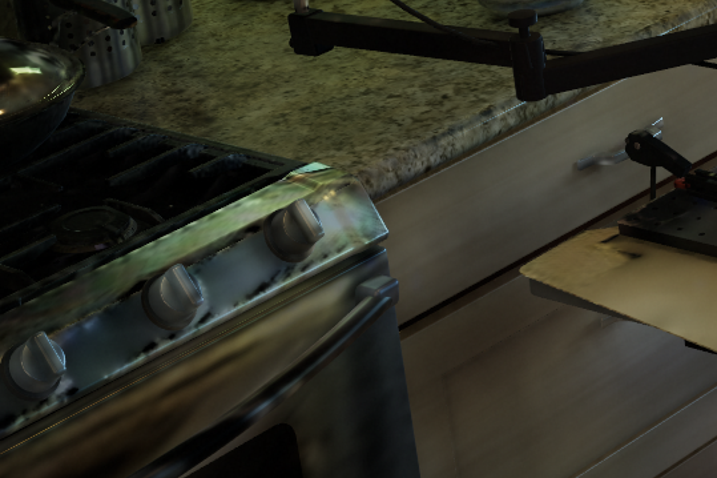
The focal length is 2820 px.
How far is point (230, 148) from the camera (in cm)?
261.4
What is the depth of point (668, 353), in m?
2.975
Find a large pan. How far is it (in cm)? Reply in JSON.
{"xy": [36, 129], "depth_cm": 256.6}
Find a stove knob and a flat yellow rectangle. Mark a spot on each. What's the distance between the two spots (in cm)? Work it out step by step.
Stove knob: pixel (165, 292), depth ≈ 233.0 cm
Flat yellow rectangle: pixel (604, 256), depth ≈ 248.2 cm
Gap across the image ≈ 35.8 cm
Depth gap = 248.2 - 233.0 = 15.2 cm
Distance = √(gap across the image² + depth gap²) = √(35.8² + 15.2²) = 38.9 cm
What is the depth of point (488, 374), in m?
2.765
